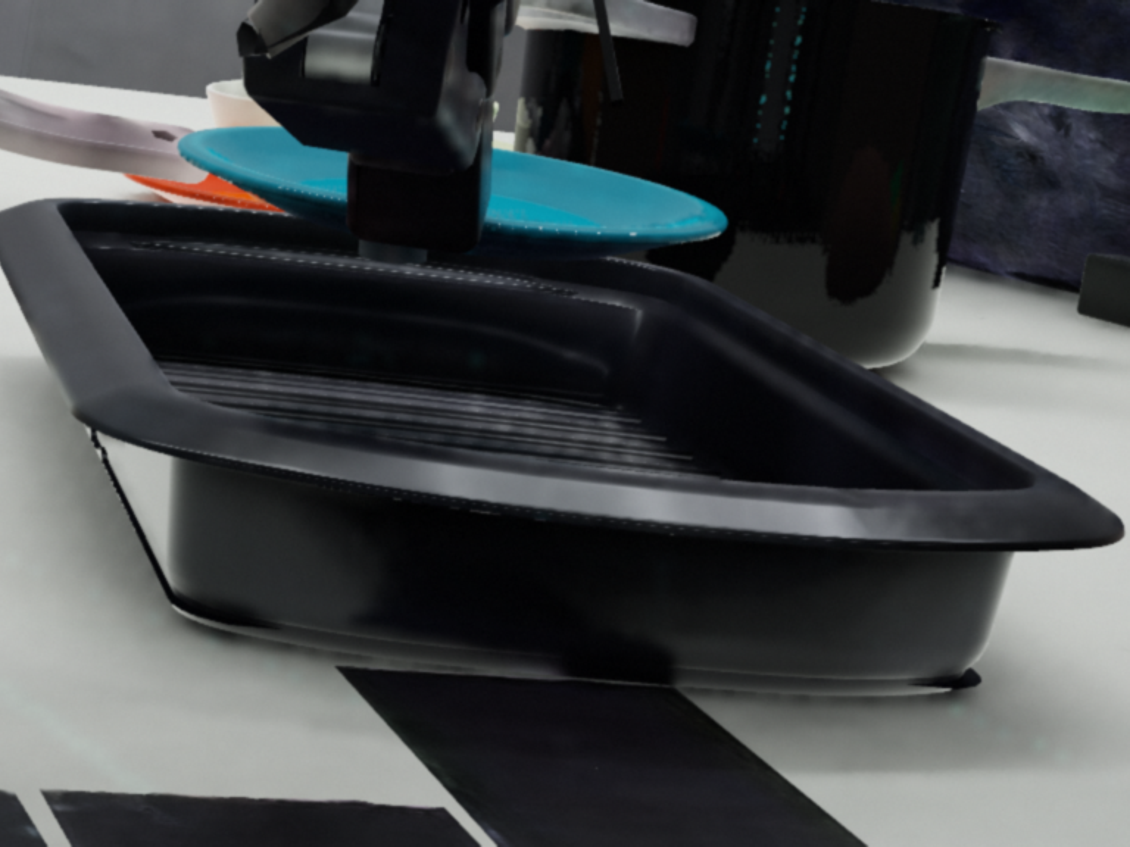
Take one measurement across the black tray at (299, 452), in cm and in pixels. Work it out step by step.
Physical span ≈ 14.6 cm
Edge pixels: (63, 398), (1113, 542)
Apparent span = sqrt((1113 - 63)^2 + (542 - 398)^2) = 1060 px
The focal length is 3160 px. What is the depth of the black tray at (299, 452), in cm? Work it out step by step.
Depth = focal length * physical span / apparent span = 3160 * 14.6 / 1060 = 43.5 cm
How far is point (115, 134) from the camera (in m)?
0.820
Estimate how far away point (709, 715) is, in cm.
42.9
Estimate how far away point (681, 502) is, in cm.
41.3
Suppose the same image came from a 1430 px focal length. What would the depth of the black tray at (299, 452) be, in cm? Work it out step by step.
Depth = focal length * physical span / apparent span = 1430 * 14.6 / 1060 = 19.7 cm
